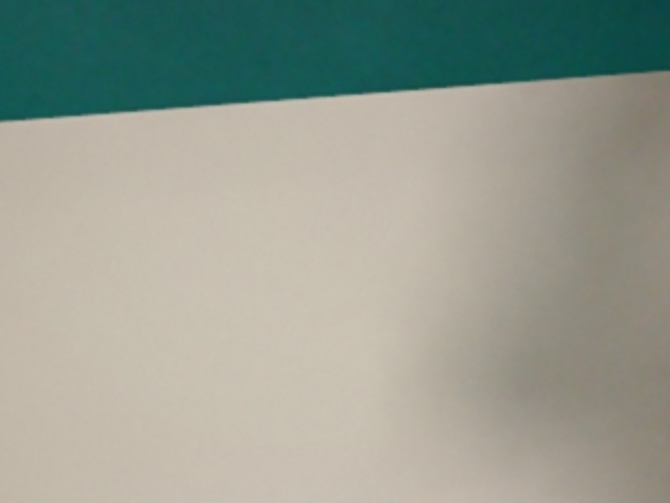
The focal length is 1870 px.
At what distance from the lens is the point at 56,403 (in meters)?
1.019

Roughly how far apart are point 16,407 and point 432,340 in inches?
9.09

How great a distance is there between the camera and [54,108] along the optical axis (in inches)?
7.73

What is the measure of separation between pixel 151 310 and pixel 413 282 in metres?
0.141

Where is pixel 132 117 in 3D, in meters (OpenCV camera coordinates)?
(-0.104, -0.069, 0.965)

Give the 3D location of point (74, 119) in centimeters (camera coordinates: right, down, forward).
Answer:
(-13.4, -6.8, 96.7)

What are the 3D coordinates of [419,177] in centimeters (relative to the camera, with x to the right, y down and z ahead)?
(4.4, -3.8, 96.7)

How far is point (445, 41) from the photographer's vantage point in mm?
192

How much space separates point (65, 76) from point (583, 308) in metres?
0.807

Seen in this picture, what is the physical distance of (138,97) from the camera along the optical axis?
0.195m

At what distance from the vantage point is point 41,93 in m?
0.196

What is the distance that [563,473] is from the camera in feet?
3.334

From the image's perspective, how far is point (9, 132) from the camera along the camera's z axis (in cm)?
97.1

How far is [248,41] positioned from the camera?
193 mm

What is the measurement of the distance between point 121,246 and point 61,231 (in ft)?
0.107

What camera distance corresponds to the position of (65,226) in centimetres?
98.6
